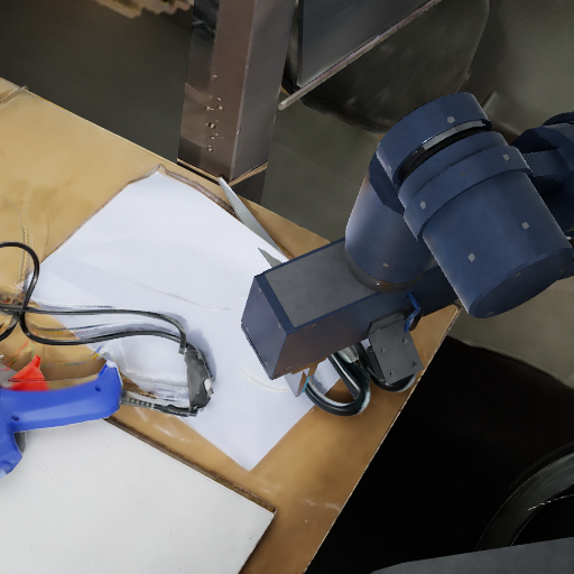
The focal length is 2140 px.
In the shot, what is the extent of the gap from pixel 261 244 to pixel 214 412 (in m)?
0.134

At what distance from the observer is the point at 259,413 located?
144.8 centimetres

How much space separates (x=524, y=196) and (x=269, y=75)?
1.320 ft

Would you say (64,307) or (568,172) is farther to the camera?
(64,307)

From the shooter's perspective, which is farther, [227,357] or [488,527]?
[488,527]

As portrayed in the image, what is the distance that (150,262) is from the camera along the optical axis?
4.916 feet

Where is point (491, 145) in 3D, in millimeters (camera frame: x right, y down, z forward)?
(109, -76, 1139)

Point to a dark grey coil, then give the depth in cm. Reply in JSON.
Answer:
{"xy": [519, 506], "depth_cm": 169.5}

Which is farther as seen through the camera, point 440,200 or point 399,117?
point 399,117

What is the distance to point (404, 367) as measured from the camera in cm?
134.8

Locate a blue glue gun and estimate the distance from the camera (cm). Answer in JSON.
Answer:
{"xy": [55, 407], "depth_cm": 140.7}

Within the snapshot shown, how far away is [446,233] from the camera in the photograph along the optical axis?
3.705 feet

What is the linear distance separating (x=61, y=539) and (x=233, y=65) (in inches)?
13.11

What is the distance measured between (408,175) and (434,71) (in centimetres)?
66.4

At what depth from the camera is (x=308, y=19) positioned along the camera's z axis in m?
1.457

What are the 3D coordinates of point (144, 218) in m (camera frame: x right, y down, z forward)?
(-0.101, -0.049, 1.515)

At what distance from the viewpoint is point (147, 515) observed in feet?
4.591

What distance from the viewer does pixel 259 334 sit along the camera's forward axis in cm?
131.6

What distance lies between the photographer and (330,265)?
129.1cm
